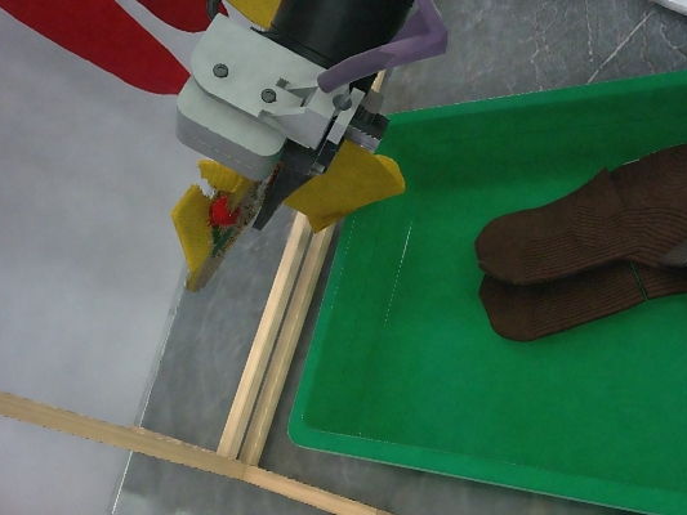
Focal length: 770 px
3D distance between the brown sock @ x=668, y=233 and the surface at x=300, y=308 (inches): 10.9
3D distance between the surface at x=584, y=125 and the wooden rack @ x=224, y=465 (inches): 13.2
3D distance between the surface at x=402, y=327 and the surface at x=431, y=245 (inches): 2.6
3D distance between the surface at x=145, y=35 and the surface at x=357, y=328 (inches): 10.3
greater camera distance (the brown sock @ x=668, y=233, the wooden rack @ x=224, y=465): wooden rack
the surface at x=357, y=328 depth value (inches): 21.4
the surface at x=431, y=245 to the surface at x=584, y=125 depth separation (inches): 3.0
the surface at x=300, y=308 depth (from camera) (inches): 23.8
